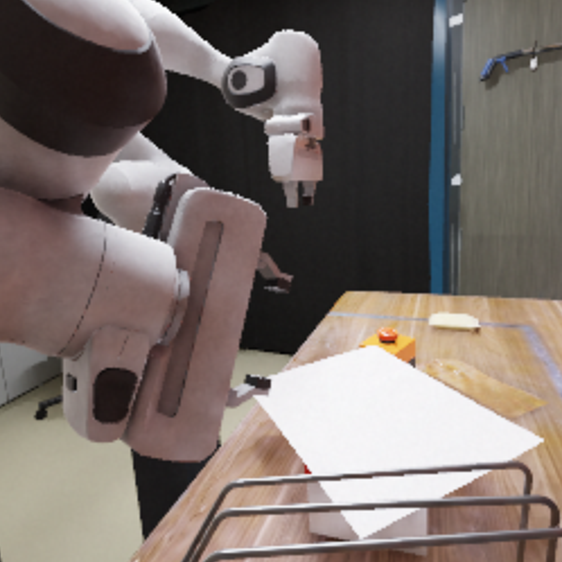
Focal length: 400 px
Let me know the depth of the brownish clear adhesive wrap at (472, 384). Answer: About 659 mm.
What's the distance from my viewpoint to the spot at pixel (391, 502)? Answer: Estimated at 179 mm.
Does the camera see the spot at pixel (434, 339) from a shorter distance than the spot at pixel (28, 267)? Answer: Nope.
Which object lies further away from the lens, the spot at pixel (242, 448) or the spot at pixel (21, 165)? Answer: The spot at pixel (242, 448) is further.
